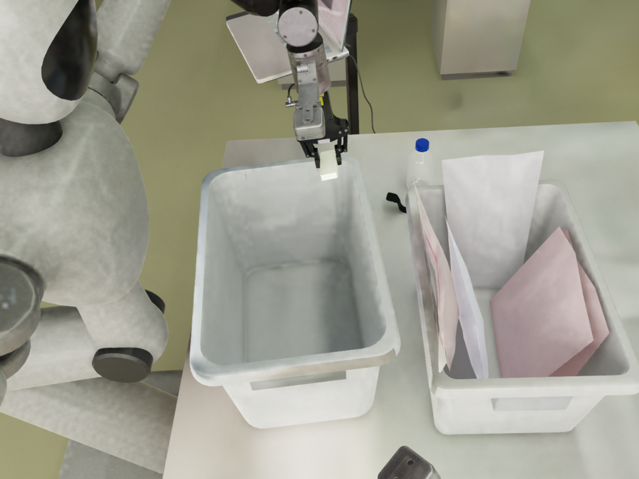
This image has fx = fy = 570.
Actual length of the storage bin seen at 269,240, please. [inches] 18.6
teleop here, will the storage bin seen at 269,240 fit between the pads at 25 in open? Yep.
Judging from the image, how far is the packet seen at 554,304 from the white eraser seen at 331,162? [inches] 17.2
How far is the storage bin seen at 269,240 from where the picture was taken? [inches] 46.7
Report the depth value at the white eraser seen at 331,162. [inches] 39.0
